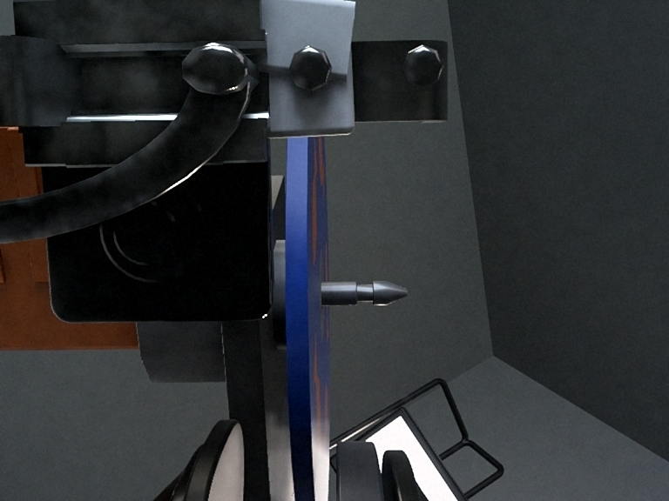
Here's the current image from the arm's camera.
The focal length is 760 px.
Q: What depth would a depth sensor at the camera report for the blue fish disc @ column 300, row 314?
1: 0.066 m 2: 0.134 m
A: 2: 0.134 m
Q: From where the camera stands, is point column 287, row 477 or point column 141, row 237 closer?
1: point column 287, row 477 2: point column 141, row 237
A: 2: point column 141, row 237
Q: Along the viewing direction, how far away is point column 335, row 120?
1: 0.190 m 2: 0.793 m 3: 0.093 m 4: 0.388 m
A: 3: 0.093 m
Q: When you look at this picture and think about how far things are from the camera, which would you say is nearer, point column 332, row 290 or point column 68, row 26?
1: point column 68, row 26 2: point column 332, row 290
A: 1: point column 68, row 26
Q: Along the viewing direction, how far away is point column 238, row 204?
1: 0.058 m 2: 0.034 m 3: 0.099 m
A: 3: 0.099 m
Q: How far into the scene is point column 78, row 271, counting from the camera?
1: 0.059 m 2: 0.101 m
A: 2: 0.101 m
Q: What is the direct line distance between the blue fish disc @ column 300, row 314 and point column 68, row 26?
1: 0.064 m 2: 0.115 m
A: 1: 0.064 m
